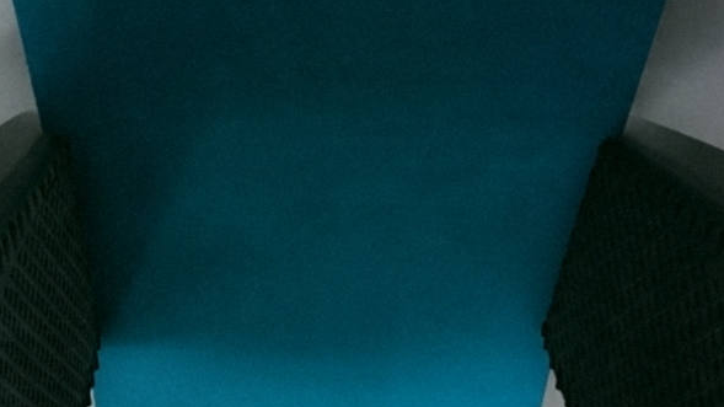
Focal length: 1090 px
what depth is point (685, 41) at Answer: 4.4 inches.
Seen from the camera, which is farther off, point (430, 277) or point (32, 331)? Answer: Point (430, 277).
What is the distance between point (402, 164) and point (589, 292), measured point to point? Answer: 0.8 inches.
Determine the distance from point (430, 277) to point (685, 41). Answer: 1.4 inches.
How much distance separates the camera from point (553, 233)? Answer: 3.9 inches.
